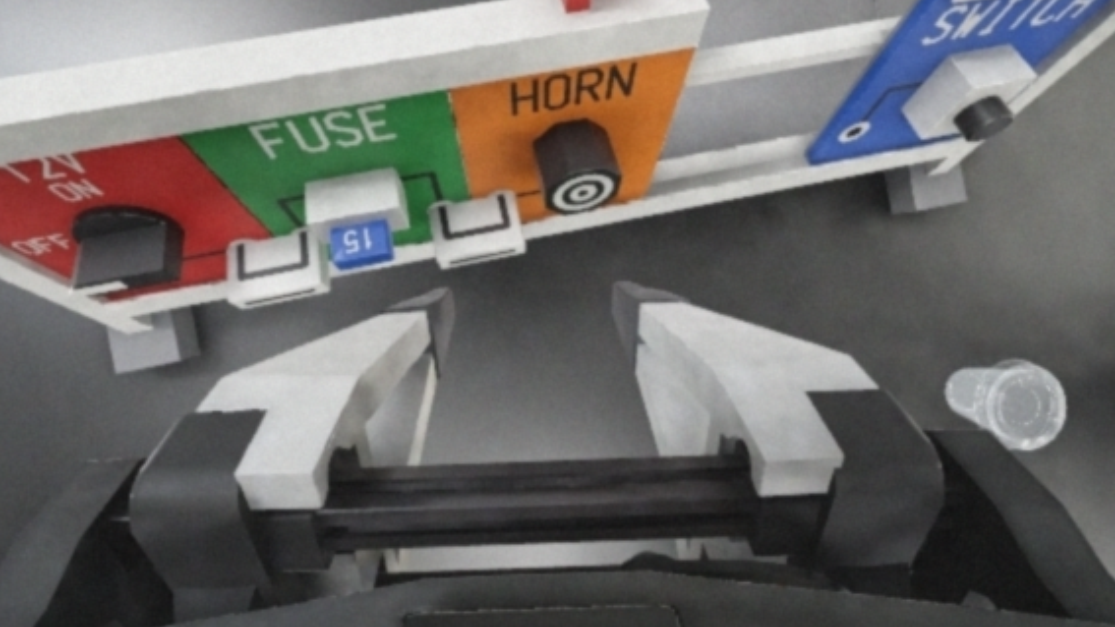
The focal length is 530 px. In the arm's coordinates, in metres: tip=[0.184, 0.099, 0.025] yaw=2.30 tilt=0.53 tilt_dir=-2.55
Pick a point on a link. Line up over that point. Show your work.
Link: at (480, 217)
Spot straight below the gripper: (514, 283)
Offset right in the picture: about -0.016 m
Offset up in the picture: about 0.029 m
Picture right, in the arm's axes = (cos(yaw), sin(yaw)) = (cos(2.30), sin(2.30)) = (-0.666, 0.746)
Picture up, in the arm's axes = (-sin(yaw), cos(yaw)) = (-0.746, -0.666)
Move = offset right * picture right + offset up * picture up = -0.016 * (-0.666, 0.746) + 0.029 * (-0.746, -0.666) = (-0.011, -0.031) m
Goal = tip + move = (0.184, 0.099) + (-0.011, -0.031) = (0.173, 0.068) m
Distance to move = sqrt((-0.011)^2 + (-0.031)^2) = 0.033 m
Lined up to begin with (within 0.02 m)? 0.033 >= 0.02, so no
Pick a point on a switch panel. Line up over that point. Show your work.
Switch panel: at (970, 81)
Spot straight below the gripper: (514, 283)
Offset right in the picture: about 0.166 m
Offset up in the picture: about 0.072 m
Picture right, in the arm's axes = (cos(yaw), sin(yaw)) = (cos(2.30), sin(2.30)) = (-0.666, 0.746)
Picture up, in the arm's axes = (-sin(yaw), cos(yaw)) = (-0.746, -0.666)
Move = offset right * picture right + offset up * picture up = 0.166 * (-0.666, 0.746) + 0.072 * (-0.746, -0.666) = (-0.164, 0.076) m
Goal = tip + move = (0.184, 0.099) + (-0.164, 0.076) = (0.020, 0.175) m
Distance to move = sqrt((-0.164)^2 + 0.076^2) = 0.181 m
Lined up to begin with (within 0.02 m)? 0.181 >= 0.02, so no
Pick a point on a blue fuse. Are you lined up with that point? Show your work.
Blue fuse: at (364, 234)
Spot straight below the gripper: (514, 283)
Offset right in the picture: about -0.056 m
Offset up in the picture: about 0.022 m
Picture right, in the arm's axes = (cos(yaw), sin(yaw)) = (cos(2.30), sin(2.30)) = (-0.666, 0.746)
Picture up, in the arm's axes = (-sin(yaw), cos(yaw)) = (-0.746, -0.666)
Move = offset right * picture right + offset up * picture up = -0.056 * (-0.666, 0.746) + 0.022 * (-0.746, -0.666) = (0.021, -0.056) m
Goal = tip + move = (0.184, 0.099) + (0.021, -0.056) = (0.205, 0.043) m
Distance to move = sqrt(0.021^2 + (-0.056)^2) = 0.060 m
Lined up (within 0.02 m)? 0.060 >= 0.02, so no
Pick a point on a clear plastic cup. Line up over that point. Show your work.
Clear plastic cup: at (958, 388)
Spot straight below the gripper: (514, 283)
Offset right in the picture: about 0.246 m
Offset up in the picture: about -0.067 m
Picture right, in the arm's axes = (cos(yaw), sin(yaw)) = (cos(2.30), sin(2.30)) = (-0.666, 0.746)
Picture up, in the arm's axes = (-sin(yaw), cos(yaw)) = (-0.746, -0.666)
Move = offset right * picture right + offset up * picture up = 0.246 * (-0.666, 0.746) + (-0.067) * (-0.746, -0.666) = (-0.114, 0.228) m
Goal = tip + move = (0.184, 0.099) + (-0.114, 0.228) = (0.070, 0.327) m
Distance to move = sqrt((-0.114)^2 + 0.228^2) = 0.255 m
Lined up to begin with (within 0.02 m)? 0.255 >= 0.02, so no
